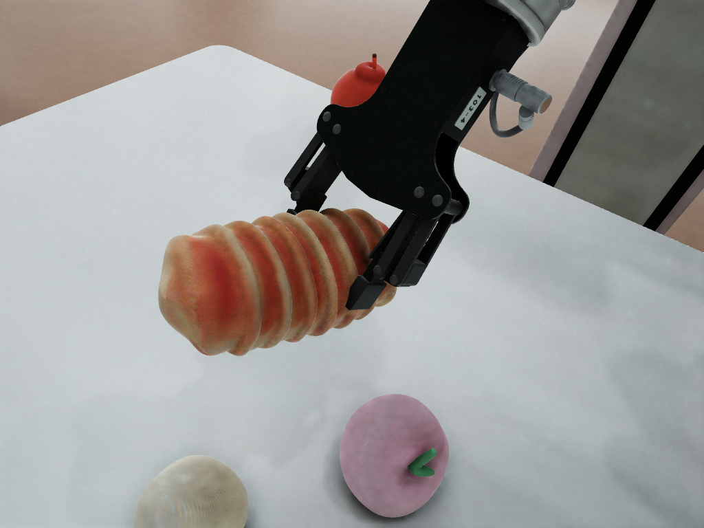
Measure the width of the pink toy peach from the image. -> About 65 millimeters, judging by the image.
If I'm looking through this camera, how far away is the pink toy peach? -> That's 274 millimeters.
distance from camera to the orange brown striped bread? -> 239 millimeters.
